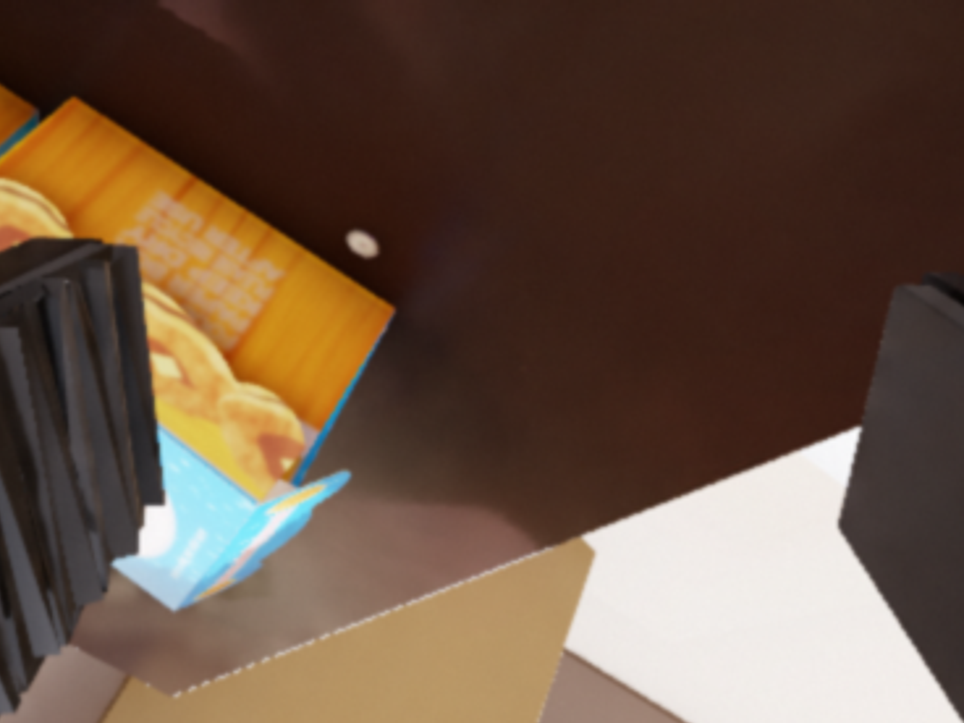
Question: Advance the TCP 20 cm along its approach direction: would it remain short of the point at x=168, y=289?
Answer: no

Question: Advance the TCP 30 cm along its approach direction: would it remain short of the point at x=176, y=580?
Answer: no

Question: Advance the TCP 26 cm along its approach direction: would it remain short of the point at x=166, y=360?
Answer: no

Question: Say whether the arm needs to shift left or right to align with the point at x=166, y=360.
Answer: The answer is left.

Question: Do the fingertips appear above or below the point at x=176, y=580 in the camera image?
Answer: In the camera image, the fingertips are above the point at x=176, y=580.

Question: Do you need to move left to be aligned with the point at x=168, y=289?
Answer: yes

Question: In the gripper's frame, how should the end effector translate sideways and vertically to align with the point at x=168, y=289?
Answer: To line the gripper up with the point at x=168, y=289 in its own frame, it should move 9.9 cm to the left and 3.5 cm down.

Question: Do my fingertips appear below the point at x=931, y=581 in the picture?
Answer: No.

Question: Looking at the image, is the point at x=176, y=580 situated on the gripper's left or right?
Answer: left

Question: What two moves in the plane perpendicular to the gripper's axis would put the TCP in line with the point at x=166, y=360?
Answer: It's 9.4 cm to the left and 4.9 cm down in the gripper's frame.

